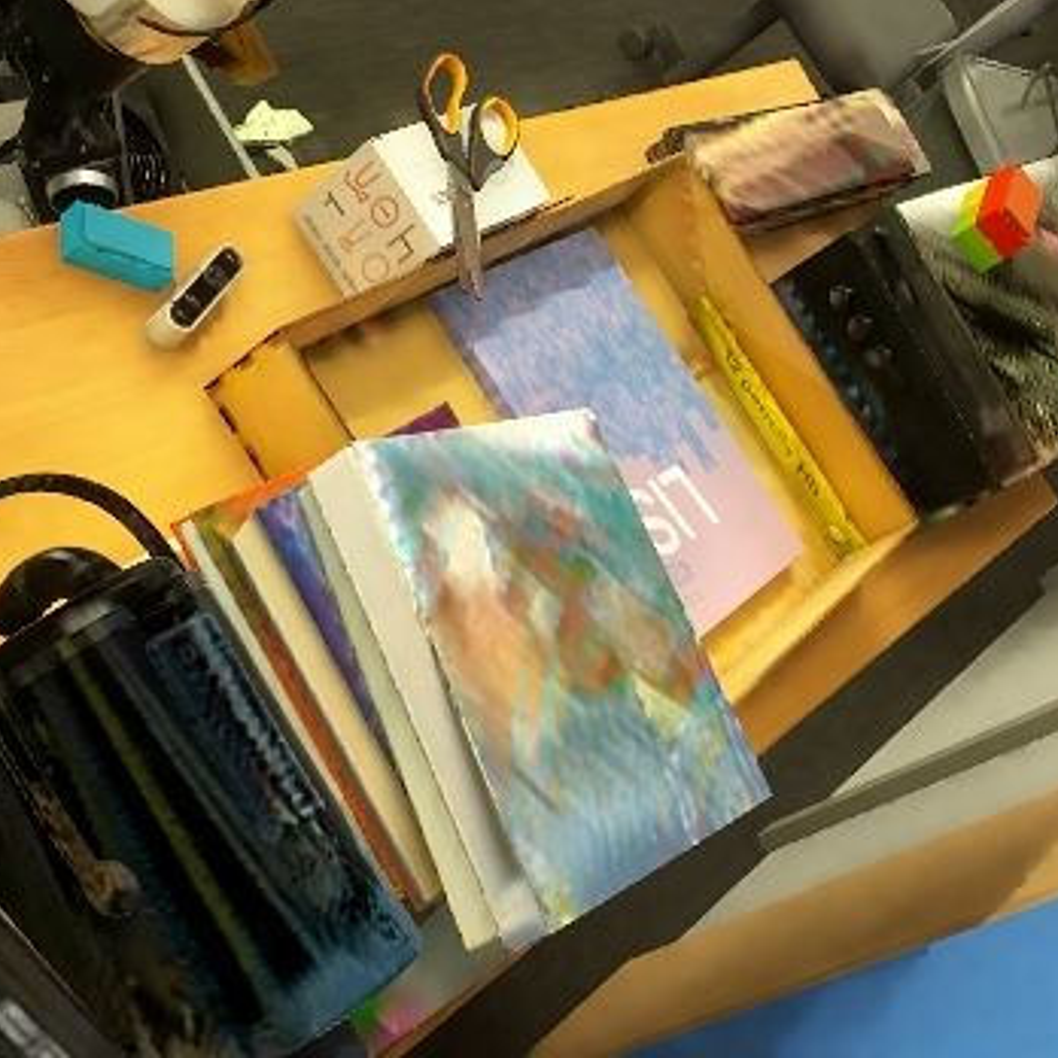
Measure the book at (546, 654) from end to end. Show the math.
True size ≈ 22.8 cm
Opposite edges: (452, 429), (641, 878)
Size in the image = √((641 - 452)² + (878 - 429)²) = 487 px
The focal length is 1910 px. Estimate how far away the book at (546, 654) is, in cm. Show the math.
Depth = focal length · true size / size in the image = 1910 · 22.8 / 487 = 89.4 cm
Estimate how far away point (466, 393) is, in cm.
130.0
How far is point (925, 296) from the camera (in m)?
1.514
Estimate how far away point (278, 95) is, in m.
2.807
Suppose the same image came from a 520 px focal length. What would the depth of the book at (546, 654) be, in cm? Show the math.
Depth = focal length · true size / size in the image = 520 · 22.8 / 487 = 24.3 cm
